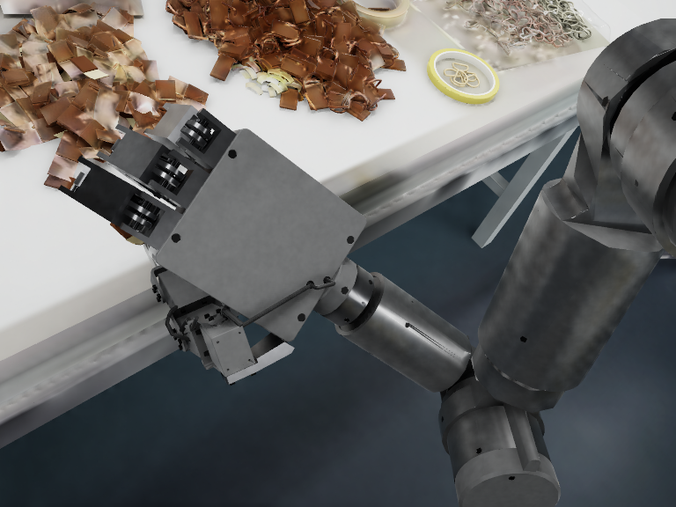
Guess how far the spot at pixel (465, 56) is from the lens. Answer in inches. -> 31.0
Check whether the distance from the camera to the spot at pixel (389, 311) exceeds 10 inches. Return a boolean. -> True
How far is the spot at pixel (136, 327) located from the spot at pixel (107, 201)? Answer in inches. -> 6.8
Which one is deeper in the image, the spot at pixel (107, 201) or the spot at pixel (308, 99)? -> spot at pixel (308, 99)
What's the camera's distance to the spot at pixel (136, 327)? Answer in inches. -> 20.1
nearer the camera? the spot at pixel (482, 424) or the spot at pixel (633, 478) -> spot at pixel (482, 424)
